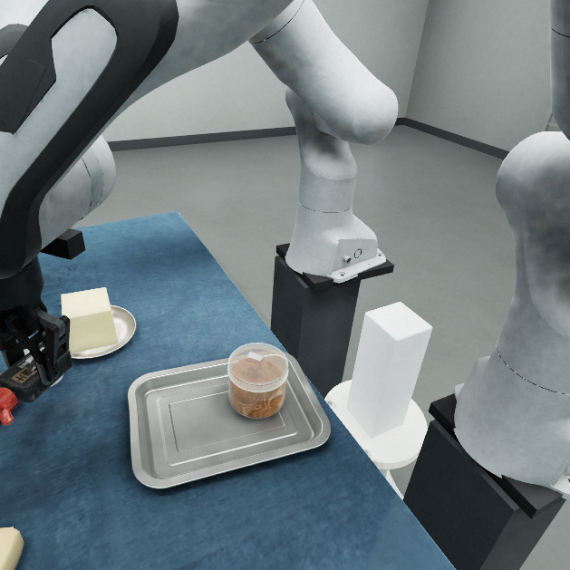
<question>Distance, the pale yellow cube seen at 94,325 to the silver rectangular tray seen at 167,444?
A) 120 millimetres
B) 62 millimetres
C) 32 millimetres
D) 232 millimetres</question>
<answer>D</answer>
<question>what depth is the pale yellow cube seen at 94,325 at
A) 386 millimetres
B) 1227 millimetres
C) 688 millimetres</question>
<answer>C</answer>
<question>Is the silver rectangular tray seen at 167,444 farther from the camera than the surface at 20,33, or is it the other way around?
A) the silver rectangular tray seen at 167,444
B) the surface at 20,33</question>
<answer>A</answer>
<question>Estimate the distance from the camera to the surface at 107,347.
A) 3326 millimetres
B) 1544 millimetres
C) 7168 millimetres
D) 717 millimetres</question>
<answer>D</answer>
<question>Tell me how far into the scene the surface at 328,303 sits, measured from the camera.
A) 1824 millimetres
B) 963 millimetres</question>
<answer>B</answer>
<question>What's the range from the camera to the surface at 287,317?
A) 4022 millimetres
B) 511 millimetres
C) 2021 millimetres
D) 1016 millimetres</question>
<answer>D</answer>
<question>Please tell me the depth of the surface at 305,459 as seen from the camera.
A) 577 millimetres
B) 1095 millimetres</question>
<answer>A</answer>
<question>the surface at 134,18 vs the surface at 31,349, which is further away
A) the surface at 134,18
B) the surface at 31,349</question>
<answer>B</answer>
